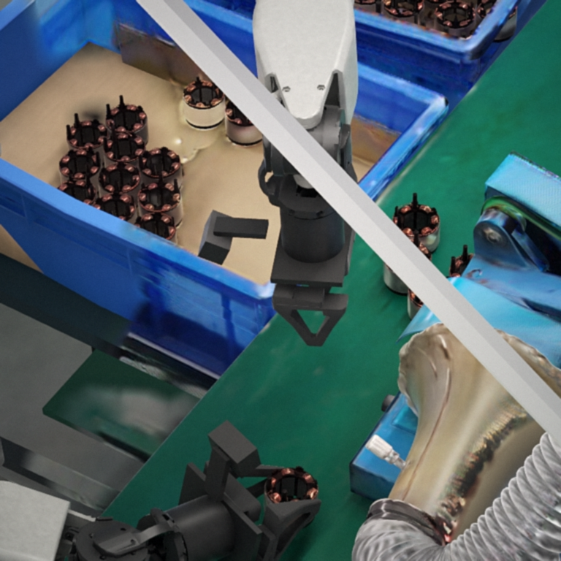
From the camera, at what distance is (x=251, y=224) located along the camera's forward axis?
2012mm

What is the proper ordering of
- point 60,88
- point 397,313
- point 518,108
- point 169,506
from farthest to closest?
point 60,88, point 518,108, point 397,313, point 169,506

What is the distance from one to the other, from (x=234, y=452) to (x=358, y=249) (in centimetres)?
45.9

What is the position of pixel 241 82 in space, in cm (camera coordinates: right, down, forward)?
(-1.7, -8.6, 96.3)

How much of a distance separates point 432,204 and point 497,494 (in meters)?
0.528

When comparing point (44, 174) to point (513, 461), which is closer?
point (513, 461)

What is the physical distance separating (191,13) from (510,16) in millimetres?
1649

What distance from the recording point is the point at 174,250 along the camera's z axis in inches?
90.68

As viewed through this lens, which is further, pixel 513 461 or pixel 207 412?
pixel 207 412

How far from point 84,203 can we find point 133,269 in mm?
88

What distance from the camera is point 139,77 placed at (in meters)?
2.667

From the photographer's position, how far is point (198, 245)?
246.5cm

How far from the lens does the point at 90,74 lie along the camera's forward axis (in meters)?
2.673

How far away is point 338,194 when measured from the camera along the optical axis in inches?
38.26

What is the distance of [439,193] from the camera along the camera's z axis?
2356mm

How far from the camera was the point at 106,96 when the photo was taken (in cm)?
264.5

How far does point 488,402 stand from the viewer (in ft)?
6.196

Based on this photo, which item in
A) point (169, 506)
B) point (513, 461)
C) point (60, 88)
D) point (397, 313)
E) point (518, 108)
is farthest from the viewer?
point (60, 88)

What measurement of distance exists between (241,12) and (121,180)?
0.909 feet

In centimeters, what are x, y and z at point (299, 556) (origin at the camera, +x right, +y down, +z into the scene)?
(1.7, 25.2, 202.4)

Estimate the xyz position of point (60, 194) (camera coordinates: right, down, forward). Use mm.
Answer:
(-236, -92, 2367)

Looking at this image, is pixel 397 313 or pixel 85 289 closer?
pixel 397 313

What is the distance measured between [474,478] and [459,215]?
52.7cm
